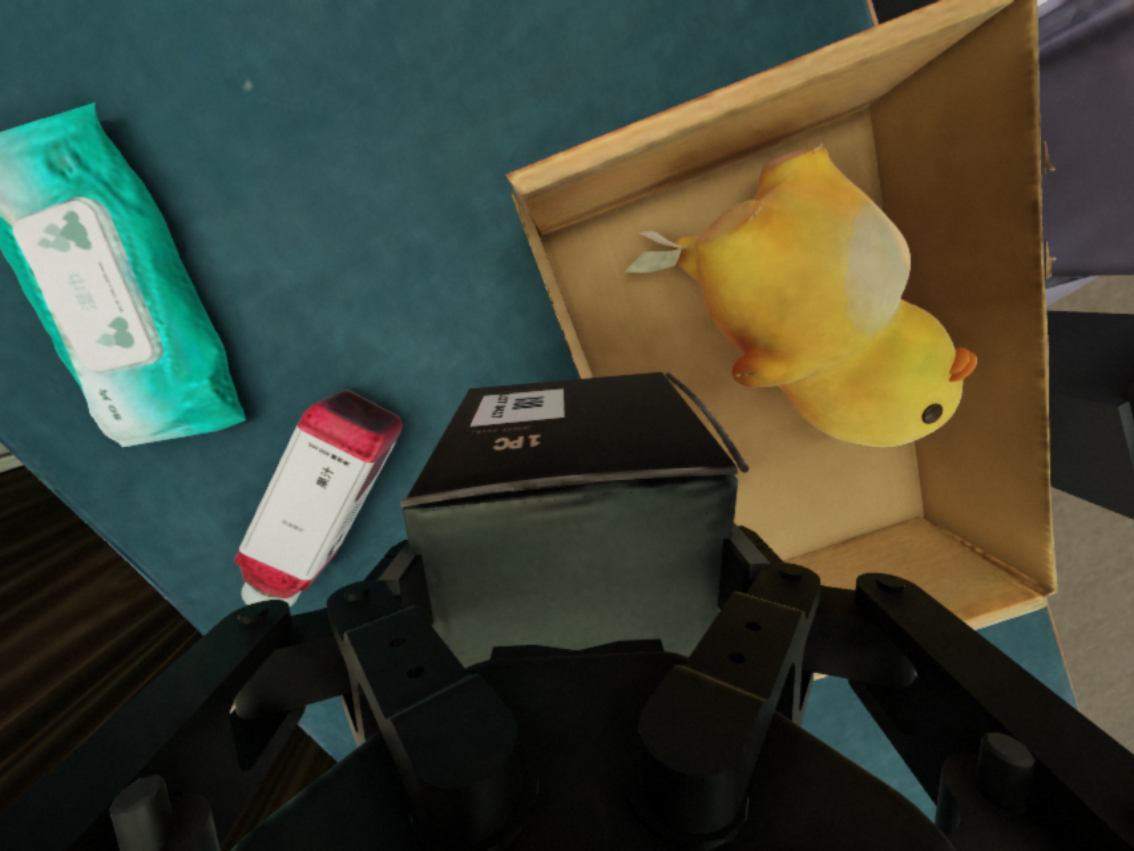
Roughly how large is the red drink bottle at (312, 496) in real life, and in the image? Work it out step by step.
Physical size ≈ 16.5 cm
Edge pixels: (261, 592), (364, 399)
Size in pixels = √((364 - 261)² + (592 - 399)²) = 219 px
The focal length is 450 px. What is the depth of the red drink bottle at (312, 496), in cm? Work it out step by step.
Distance = focal length · physical size / size in pixels = 450 · 16.5 / 219 = 33.9 cm
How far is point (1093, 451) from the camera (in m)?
0.445
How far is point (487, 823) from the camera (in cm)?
4.9
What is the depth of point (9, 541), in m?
0.588
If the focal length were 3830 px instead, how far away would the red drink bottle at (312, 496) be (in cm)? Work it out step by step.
Distance = focal length · physical size / size in pixels = 3830 · 16.5 / 219 = 288.6 cm
